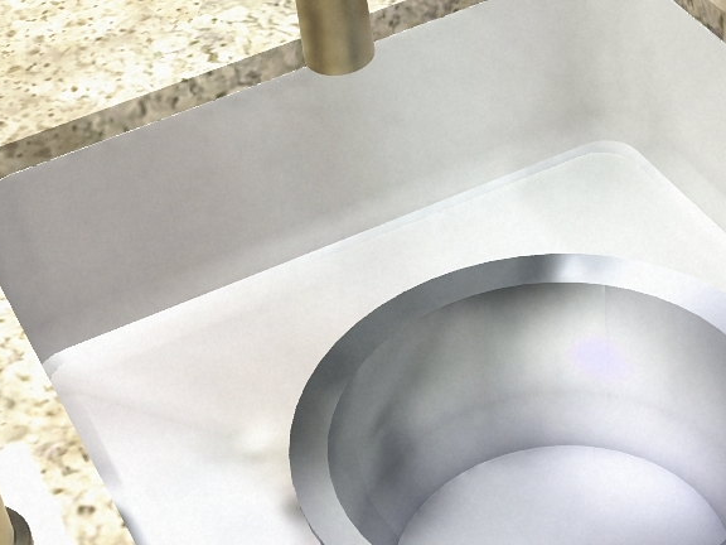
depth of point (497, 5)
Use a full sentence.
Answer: In this image, the depth of point (497, 5) is roughly 1089 mm.
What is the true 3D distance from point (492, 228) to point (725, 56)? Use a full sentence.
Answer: In the real scene, point (492, 228) and point (725, 56) are separated by 181 mm, point to point.
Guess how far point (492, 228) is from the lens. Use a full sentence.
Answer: Point (492, 228) lies at roughly 1126 mm from the camera.
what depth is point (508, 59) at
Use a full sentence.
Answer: From where the picture was taken, point (508, 59) is about 1114 mm away.
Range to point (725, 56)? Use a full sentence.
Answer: The distance from the camera to point (725, 56) is 1026 mm.
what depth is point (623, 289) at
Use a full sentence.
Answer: Point (623, 289) sits 919 mm from the camera.
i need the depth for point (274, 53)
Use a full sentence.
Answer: The camera sees point (274, 53) at a depth of 1041 mm.
